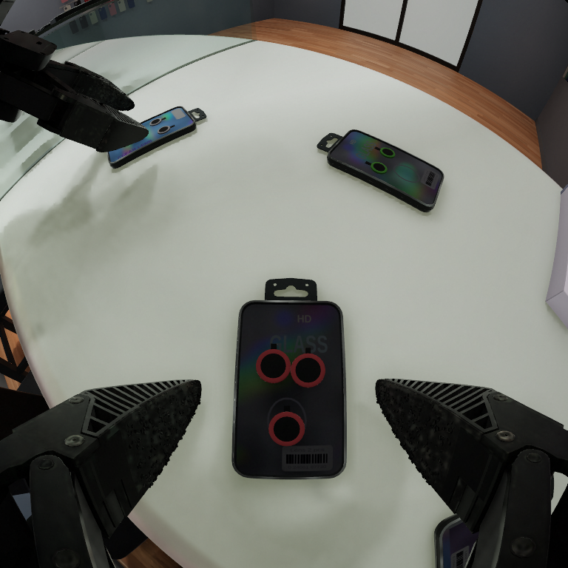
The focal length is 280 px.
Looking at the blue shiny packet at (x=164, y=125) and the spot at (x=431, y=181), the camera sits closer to the spot at (x=431, y=181).
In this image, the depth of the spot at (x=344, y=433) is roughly one hundred fifteen millimetres.
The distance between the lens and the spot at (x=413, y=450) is seventy-six millimetres.
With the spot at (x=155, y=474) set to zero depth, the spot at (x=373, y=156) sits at one hundred thirty millimetres.
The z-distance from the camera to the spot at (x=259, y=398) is one hundred twenty-five millimetres.
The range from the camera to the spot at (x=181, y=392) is ninety-four millimetres.
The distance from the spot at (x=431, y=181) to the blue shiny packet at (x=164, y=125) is two hundred fifty-one millimetres.
